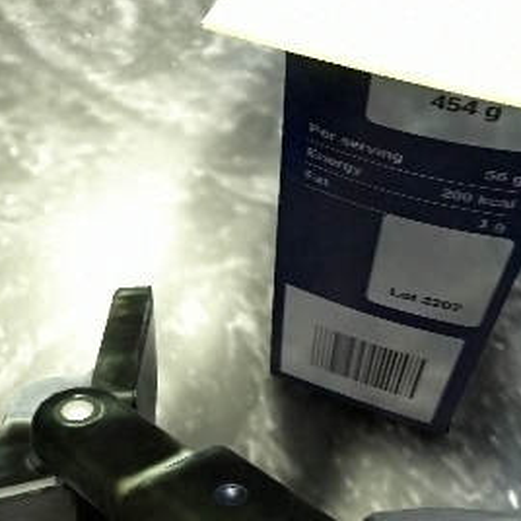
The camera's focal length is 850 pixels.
Operator: Tell me how to nudge the arm so it's aiming right at point (x=284, y=415). In inches, please. Return JSON. Use signs: + is right and down.
Robot: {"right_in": -0.6, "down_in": 1.4}
Operator: What move in the plane at right angles to the fingers makes the tool tip face point (x=457, y=416) head-on (inches)? Return JSON. Positive means right and down.
Robot: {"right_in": 0.9, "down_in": 1.4}
Operator: Still short of point (x=245, y=317) after the jaws advance 3in straight ahead? Return JSON.
Robot: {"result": false}
